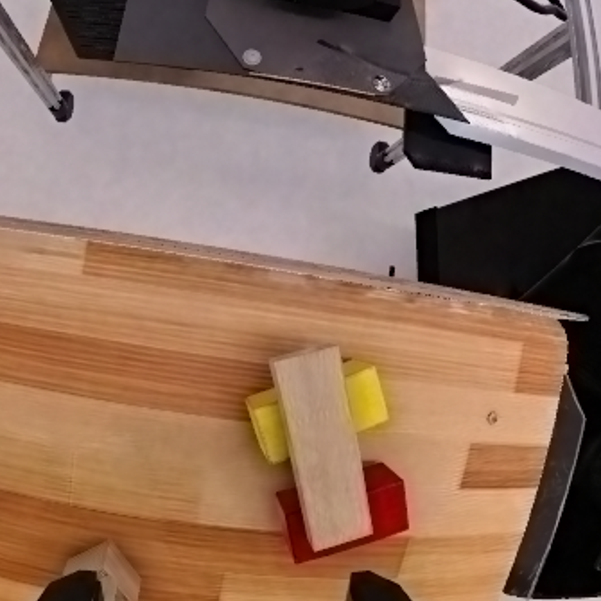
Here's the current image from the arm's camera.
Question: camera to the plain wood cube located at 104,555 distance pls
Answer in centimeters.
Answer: 21.3 cm

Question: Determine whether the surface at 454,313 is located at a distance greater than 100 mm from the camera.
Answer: yes

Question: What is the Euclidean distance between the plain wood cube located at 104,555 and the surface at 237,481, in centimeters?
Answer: 7.8 cm

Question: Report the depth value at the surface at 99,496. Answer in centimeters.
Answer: 22.8 cm

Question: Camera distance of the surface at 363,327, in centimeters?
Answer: 25.6 cm

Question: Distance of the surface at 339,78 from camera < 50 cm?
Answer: yes

